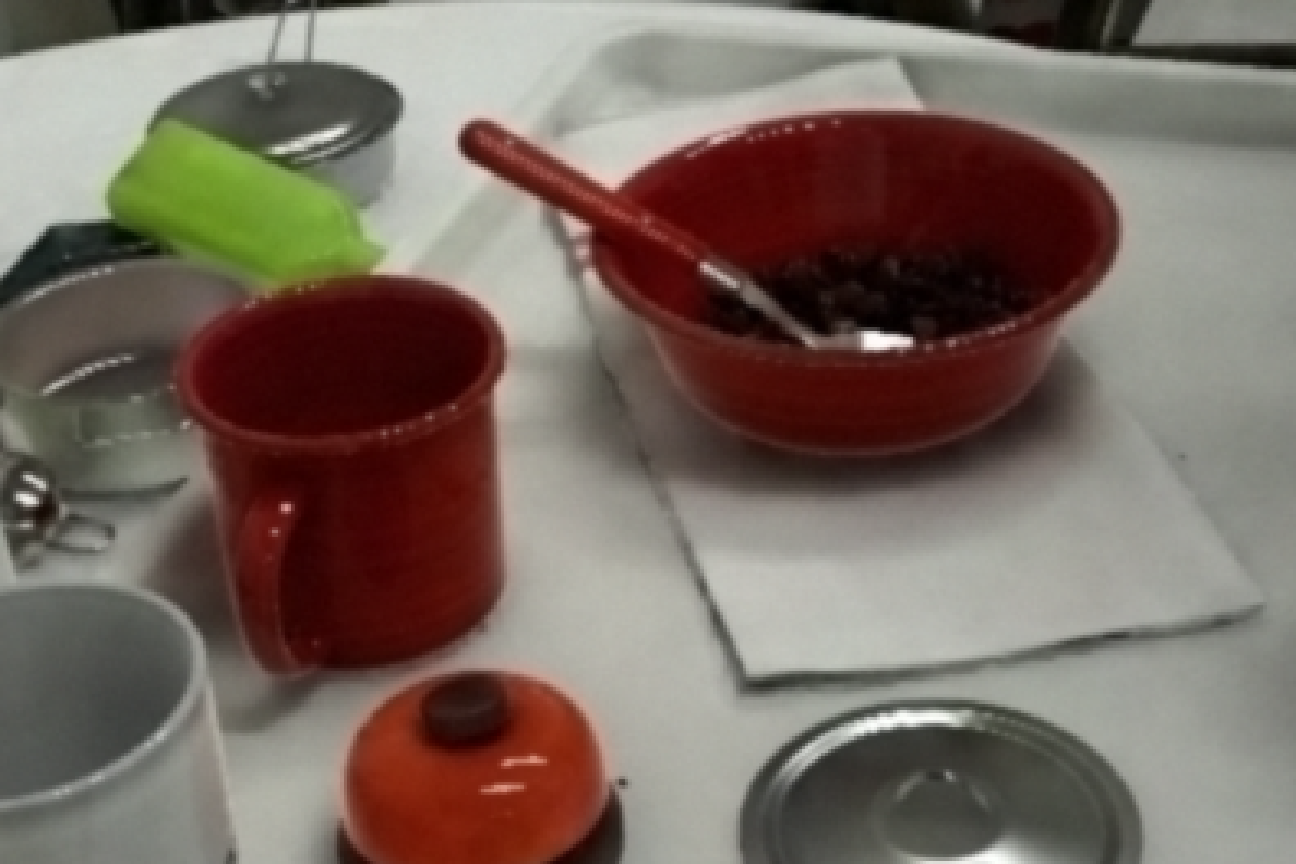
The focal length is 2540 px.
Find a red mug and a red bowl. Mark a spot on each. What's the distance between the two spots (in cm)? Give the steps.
Red mug: pixel (342, 394), depth ~ 75.4 cm
Red bowl: pixel (927, 175), depth ~ 85.7 cm
Difference across the image ~ 19.8 cm
Depth difference = 85.7 - 75.4 = 10.3 cm
Straight-line distance = sqrt(difference across the image**2 + depth difference**2) = sqrt(19.8**2 + 10.3**2) = 22.3 cm
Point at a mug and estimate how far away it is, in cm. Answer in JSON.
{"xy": [93, 849], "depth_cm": 52.4}
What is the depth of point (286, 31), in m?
1.147
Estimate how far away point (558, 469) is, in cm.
79.0
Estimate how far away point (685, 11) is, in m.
1.130
